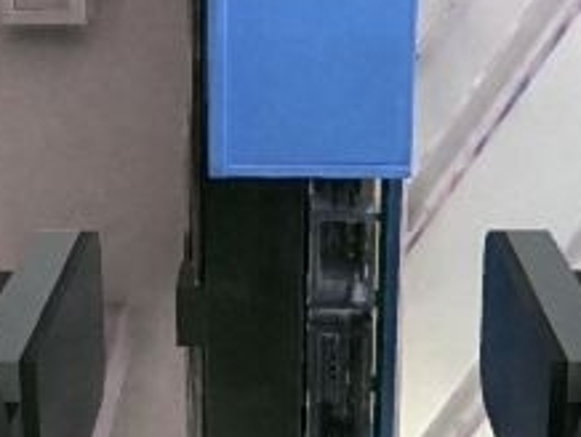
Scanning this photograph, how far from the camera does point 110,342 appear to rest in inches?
11.60

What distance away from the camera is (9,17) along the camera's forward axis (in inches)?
11.00

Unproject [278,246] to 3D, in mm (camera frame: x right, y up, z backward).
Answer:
(-1, -3, -152)

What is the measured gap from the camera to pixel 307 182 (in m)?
0.157

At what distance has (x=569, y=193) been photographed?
31.2cm

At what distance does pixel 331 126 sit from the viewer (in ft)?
0.474

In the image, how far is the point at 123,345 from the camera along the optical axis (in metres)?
0.307

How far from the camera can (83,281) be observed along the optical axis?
0.146 metres

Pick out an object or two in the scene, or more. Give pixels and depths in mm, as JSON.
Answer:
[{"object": "disk", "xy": [286, 246], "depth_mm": 152}]

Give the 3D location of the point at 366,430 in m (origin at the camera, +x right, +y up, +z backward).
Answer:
(0.009, -0.025, -0.160)

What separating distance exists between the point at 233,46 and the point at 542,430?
0.165 feet

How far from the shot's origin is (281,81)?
0.143 m

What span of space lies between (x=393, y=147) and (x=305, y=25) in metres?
0.017
